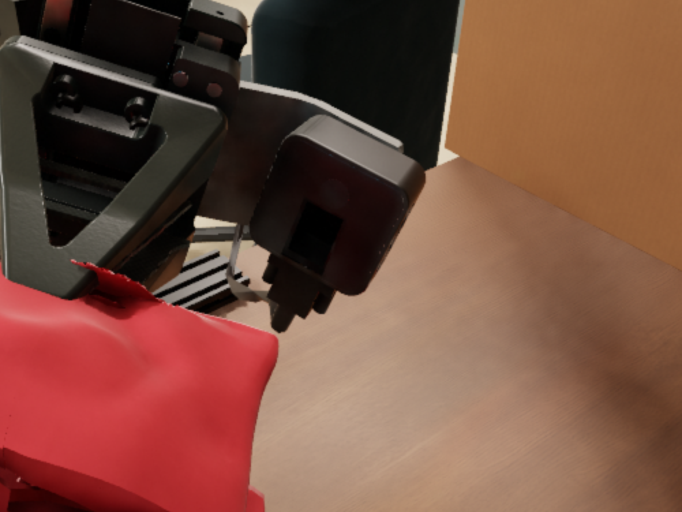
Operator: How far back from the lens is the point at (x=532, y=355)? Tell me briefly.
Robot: The camera is separated from the point at (x=532, y=355) by 27.1 inches.
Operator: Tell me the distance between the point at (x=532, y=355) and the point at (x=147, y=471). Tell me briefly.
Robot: distance from the point at (x=532, y=355) to the point at (x=147, y=471) is roughly 23.7 inches
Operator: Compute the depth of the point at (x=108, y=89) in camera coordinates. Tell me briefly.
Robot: Along the camera's viewing axis, the point at (x=108, y=89) is 7.8 inches out.
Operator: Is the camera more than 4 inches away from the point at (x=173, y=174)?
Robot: yes
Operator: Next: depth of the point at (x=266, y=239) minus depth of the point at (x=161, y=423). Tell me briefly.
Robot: In this image, the point at (x=266, y=239) is behind the point at (x=161, y=423) by roughly 4.2 inches.
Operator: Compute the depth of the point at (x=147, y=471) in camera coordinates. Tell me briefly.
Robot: In camera coordinates, the point at (x=147, y=471) has a depth of 4.8 inches.
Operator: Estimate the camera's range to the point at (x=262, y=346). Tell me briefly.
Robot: The depth of the point at (x=262, y=346) is 6.9 inches.
